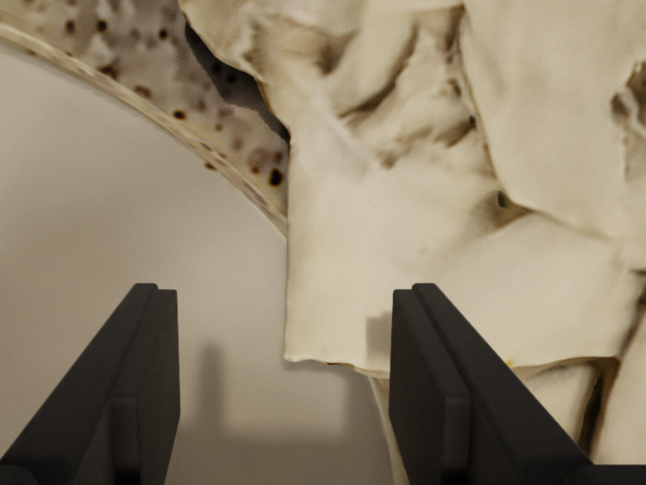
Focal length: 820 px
**How far must the end effector move forward until its tips are level with the point at [365, 109]? Tell me briefly.**
Roughly 7.2 centimeters ahead of the tips.

**Fingertips to the point at [542, 45], what's the distance? Tell me briefly.**
Distance is 10.4 centimeters.

**State whether the point at [365, 109] appears left or right of the gripper. Tell me briefly.**
The point at [365, 109]? right.

**Looking at the wrist camera feed, what's the up/down separation between the point at [365, 109] and the gripper's pointing line? Tell me briefly.**
Just 3.3 centimeters up.

**side-to-side offset of the point at [575, 216] from fingertips
Tell me briefly.**
6.9 centimeters to the right.

**Distance the end effector must still advance to draw even with the point at [575, 216]? Tell me briefly.**
6.1 centimeters.

